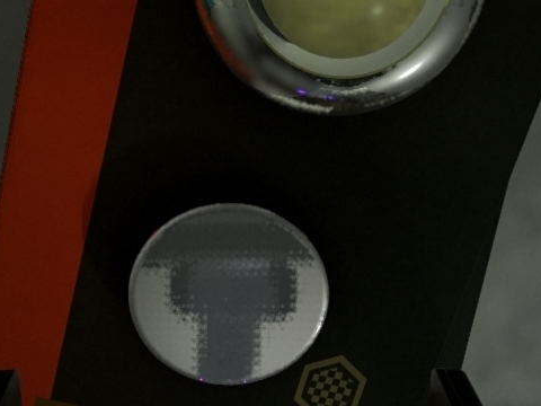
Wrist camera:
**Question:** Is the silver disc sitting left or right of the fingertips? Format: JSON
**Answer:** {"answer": "right"}

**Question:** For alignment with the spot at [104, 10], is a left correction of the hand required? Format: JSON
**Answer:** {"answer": true}

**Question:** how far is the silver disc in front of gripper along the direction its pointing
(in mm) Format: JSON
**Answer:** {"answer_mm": 71}

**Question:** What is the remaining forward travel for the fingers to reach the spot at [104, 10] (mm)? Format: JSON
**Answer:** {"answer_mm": 87}

